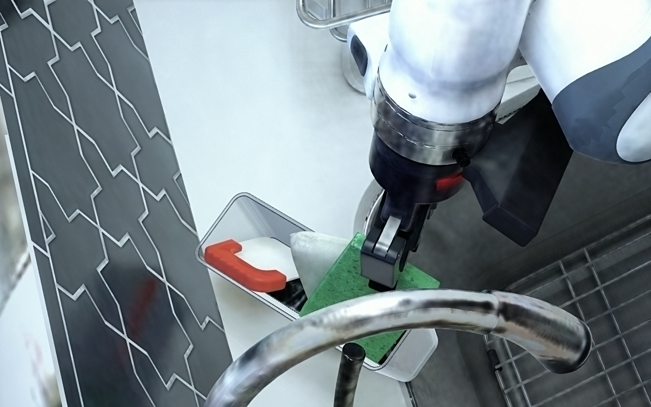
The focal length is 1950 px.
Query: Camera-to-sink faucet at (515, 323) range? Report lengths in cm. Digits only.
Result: 123
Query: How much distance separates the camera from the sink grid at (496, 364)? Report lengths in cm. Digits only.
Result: 181
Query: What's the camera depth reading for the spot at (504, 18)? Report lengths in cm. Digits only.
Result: 125
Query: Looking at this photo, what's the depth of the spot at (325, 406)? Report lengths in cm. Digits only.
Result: 161
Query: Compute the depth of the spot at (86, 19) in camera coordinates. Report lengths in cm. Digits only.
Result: 175
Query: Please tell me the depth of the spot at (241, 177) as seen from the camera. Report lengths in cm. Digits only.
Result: 176
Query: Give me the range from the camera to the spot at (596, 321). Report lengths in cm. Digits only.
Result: 182
